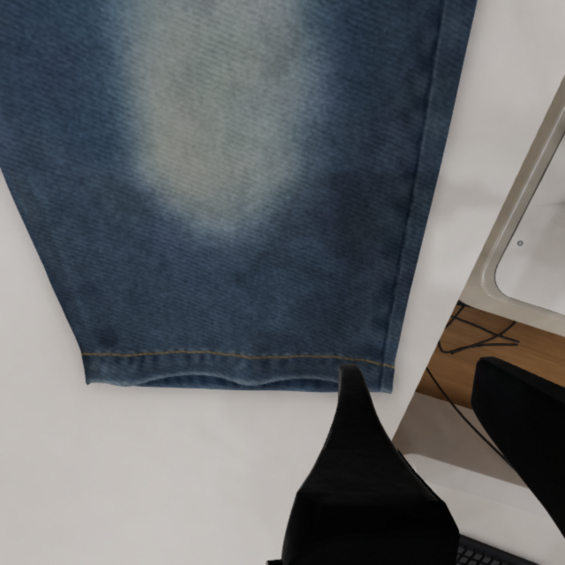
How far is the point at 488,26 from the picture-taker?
14.3 cm

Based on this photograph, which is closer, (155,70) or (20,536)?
(155,70)

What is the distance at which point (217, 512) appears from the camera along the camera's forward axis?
222 millimetres

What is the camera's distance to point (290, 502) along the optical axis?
216 millimetres

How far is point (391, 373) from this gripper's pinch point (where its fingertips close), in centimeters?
7.0

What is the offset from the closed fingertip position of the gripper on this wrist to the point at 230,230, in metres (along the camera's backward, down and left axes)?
(-0.050, -0.063, 0.075)

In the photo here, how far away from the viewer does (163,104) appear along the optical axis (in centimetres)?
15.3

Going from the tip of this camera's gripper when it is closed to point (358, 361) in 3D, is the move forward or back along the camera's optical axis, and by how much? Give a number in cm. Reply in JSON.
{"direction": "forward", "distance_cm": 6.4}

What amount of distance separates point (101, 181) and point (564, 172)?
1.923 ft

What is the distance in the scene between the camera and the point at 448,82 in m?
0.145

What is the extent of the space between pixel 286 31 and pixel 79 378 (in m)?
0.226

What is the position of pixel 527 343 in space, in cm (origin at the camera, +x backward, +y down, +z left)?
(-94.4, 18.4, -73.5)

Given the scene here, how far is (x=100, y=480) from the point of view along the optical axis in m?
0.220

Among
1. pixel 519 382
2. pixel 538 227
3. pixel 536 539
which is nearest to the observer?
pixel 519 382

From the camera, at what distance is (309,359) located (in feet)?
0.595

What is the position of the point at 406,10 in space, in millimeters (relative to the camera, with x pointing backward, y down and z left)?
(-136, -118, -54)

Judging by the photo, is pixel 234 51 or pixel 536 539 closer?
pixel 234 51

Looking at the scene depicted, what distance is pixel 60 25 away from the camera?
136 mm

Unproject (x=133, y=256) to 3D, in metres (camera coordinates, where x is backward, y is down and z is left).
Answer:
(-0.170, -0.014, 0.080)

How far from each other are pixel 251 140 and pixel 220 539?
26.8 centimetres

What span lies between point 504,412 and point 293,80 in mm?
158

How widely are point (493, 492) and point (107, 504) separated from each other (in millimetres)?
708

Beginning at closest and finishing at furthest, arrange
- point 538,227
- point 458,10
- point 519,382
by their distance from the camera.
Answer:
point 519,382, point 458,10, point 538,227

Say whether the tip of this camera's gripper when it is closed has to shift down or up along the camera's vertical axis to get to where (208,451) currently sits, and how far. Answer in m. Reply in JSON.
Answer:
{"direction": "down", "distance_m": 0.076}

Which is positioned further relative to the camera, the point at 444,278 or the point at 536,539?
the point at 536,539

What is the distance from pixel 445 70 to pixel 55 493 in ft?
1.157

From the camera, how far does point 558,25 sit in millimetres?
141
